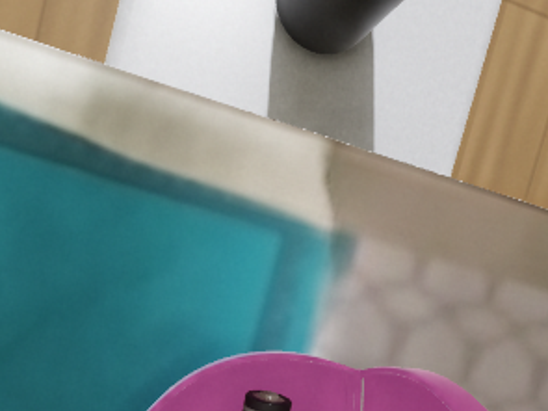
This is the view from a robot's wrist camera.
The extra depth of the surface at (508, 84) over the surface at (190, 19) is 365 mm.
The depth of the surface at (396, 149) is 780 mm.
Behind the surface at (420, 17), at a greater camera distance, sits the surface at (489, 175), by 293 mm.
Looking at the surface at (496, 129) and the surface at (155, 56), the camera sits closer to the surface at (155, 56).
distance from the surface at (508, 84) to the surface at (489, 175) is roughly 169 mm
